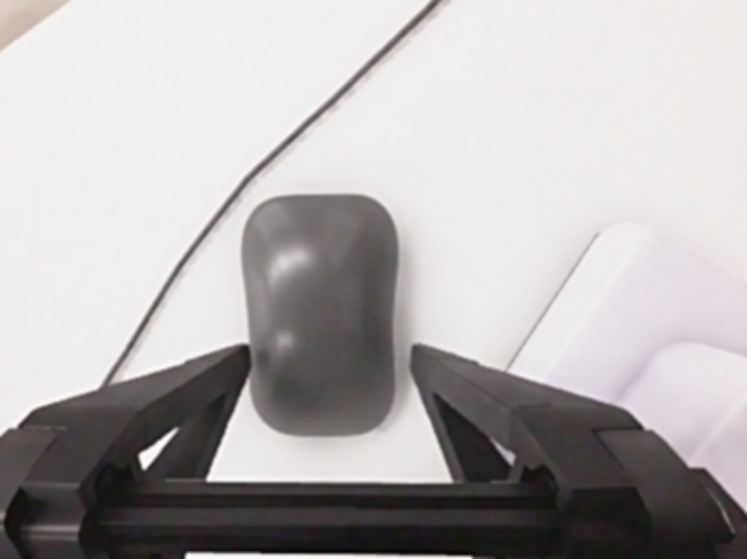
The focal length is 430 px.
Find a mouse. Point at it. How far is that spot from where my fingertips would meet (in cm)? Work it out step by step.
Where the fingertips would meet: at (327, 353), depth ≈ 16.3 cm
Mouse: at (297, 270), depth ≈ 15.5 cm
Ahead = object depth - fingertip depth = 15.5 - 16.3 = -0.8 cm
Right of the fingertips ≈ -1.1 cm
Down from the fingertips ≈ -3.0 cm
Total distance = √(ahead² + right² + down²) = √((-0.8)² + (-1.1)² + (-3.0)²) = 3.3 cm
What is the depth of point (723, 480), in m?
0.125
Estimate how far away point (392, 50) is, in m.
0.173
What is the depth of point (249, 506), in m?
0.086
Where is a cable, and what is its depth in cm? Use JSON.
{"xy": [230, 198], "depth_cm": 18.3}
